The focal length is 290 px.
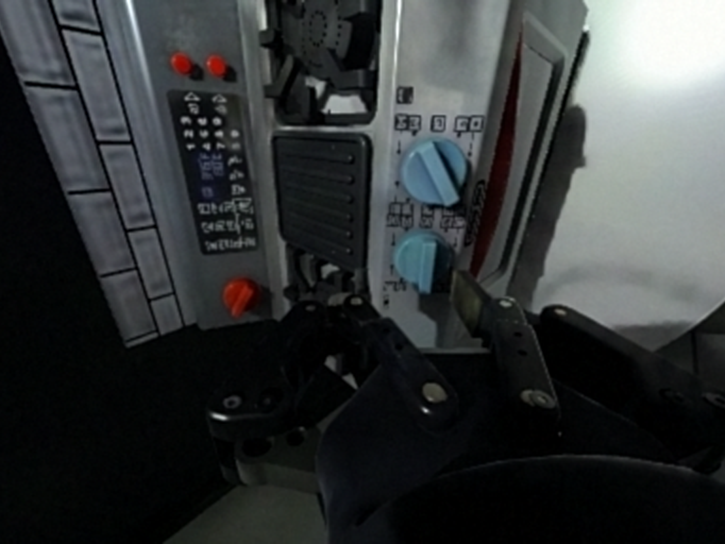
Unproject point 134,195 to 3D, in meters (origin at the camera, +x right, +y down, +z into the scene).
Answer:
(-0.221, -0.074, 0.278)

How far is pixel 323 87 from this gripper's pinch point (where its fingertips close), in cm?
19.4

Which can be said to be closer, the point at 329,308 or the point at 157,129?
the point at 329,308

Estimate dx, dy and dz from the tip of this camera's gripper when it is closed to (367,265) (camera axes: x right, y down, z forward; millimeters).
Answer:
(-25, -11, 60)

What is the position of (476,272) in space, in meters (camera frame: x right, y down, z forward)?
(0.107, 0.001, 0.274)

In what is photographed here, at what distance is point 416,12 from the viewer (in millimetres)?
156

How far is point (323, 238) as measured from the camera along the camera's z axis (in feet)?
0.82

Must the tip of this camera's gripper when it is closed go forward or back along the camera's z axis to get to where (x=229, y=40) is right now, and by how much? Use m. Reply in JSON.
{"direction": "forward", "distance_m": 0.082}

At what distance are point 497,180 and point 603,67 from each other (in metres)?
0.29

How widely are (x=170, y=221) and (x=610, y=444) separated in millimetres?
367

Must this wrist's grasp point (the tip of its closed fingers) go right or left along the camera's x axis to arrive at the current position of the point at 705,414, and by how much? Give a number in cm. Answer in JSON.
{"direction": "right", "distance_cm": 5.6}

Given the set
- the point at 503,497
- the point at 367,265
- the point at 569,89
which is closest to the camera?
the point at 503,497

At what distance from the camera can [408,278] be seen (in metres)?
0.21

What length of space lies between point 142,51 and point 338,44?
0.17 m

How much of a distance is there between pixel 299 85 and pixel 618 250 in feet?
1.50

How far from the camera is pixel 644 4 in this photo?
0.33 m

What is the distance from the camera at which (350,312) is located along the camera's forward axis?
0.12 m

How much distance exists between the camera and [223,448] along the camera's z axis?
0.08 m

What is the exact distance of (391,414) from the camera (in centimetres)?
7.4

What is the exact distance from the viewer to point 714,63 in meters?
0.31

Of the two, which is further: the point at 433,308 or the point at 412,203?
the point at 433,308

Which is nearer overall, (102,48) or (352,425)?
(352,425)

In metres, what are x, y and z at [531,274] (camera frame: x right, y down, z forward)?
(0.286, 0.005, 0.495)

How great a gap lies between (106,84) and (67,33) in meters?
0.04

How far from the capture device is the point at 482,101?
0.571 ft

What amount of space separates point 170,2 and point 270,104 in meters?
0.10

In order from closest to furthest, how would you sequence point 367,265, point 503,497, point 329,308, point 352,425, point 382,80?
1. point 503,497
2. point 352,425
3. point 329,308
4. point 382,80
5. point 367,265
